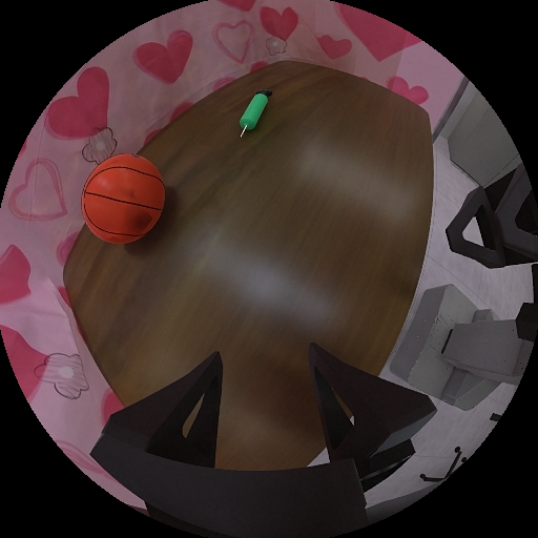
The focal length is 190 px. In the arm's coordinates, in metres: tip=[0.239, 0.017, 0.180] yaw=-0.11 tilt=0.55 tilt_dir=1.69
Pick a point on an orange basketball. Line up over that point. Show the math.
Orange basketball: at (120, 186)
Going straight down, the gripper lands at: (278, 335)
Gap right in the image ≈ -0.152 m
Gap up in the image ≈ 0.159 m
Image right, in the arm's axes = (cos(yaw), sin(yaw)) = (cos(-0.11), sin(-0.11)) = (0.994, -0.110)
Image up, in the arm's axes = (-sin(yaw), cos(yaw)) = (0.110, 0.994)
Move = gap right × image right + gap up × image up = -0.152 × (0.994, -0.110) + 0.159 × (0.110, 0.994) = (-0.134, 0.175) m
New position = tip + move = (0.239, 0.017) + (-0.134, 0.175) = (0.105, 0.192) m
Distance to move = √((-0.134)² + 0.175²) = 0.220 m
Lined up already (within 0.02 m)? 0.220 ≥ 0.02, so no
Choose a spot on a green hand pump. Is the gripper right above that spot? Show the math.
Green hand pump: at (247, 121)
Going straight down, the gripper lands at: (278, 335)
Gap right in the image ≈ -0.023 m
Gap up in the image ≈ 0.328 m
Image right, in the arm's axes = (cos(yaw), sin(yaw)) = (cos(-0.11), sin(-0.11)) = (0.994, -0.110)
Image up, in the arm's axes = (-sin(yaw), cos(yaw)) = (0.110, 0.994)
Move = gap right × image right + gap up × image up = -0.023 × (0.994, -0.110) + 0.328 × (0.110, 0.994) = (0.013, 0.329) m
New position = tip + move = (0.239, 0.017) + (0.013, 0.329) = (0.252, 0.346) m
Distance to move = √(0.013² + 0.329²) = 0.329 m
Lined up (within 0.02 m)? 0.329 ≥ 0.02, so no
